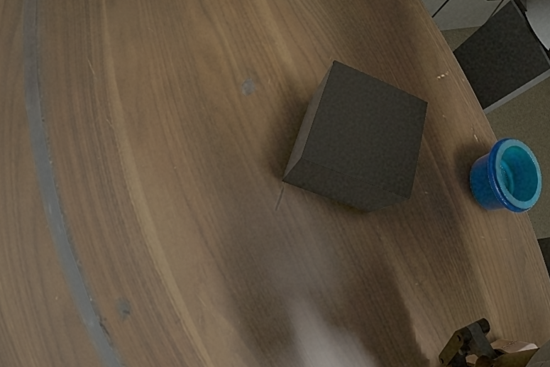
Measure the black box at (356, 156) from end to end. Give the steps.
Actual size ≈ 11.1 cm
Edges: (340, 202), (384, 81)
Size in pixels = √((384 − 340)² + (202 − 81)²) = 129 px
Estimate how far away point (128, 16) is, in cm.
30.6
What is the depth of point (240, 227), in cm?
28.6
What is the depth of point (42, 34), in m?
0.27
